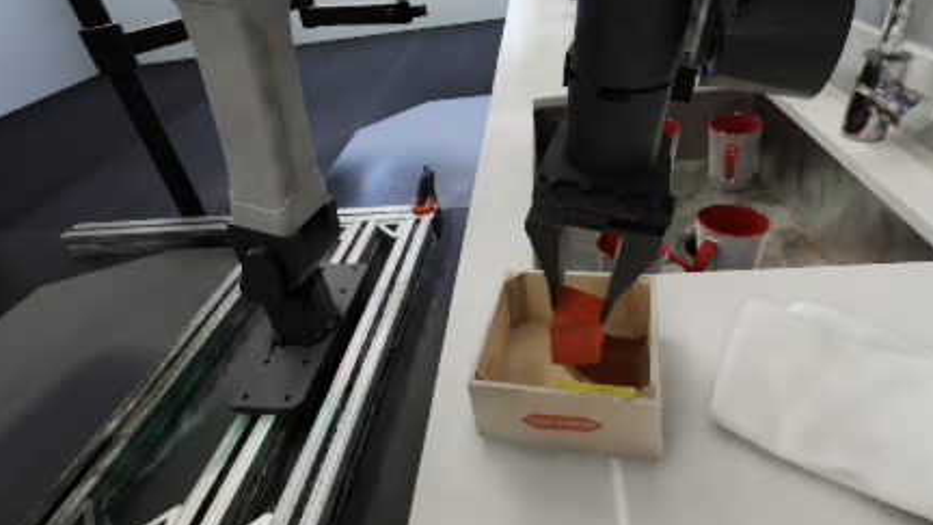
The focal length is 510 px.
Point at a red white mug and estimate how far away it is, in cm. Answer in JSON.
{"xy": [728, 163], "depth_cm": 89.6}
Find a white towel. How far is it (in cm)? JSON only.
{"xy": [897, 431], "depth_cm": 33.3}
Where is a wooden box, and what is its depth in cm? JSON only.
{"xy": [517, 379], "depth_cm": 43.1}
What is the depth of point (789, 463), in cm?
34.7
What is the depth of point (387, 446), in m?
0.445
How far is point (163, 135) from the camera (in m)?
0.750
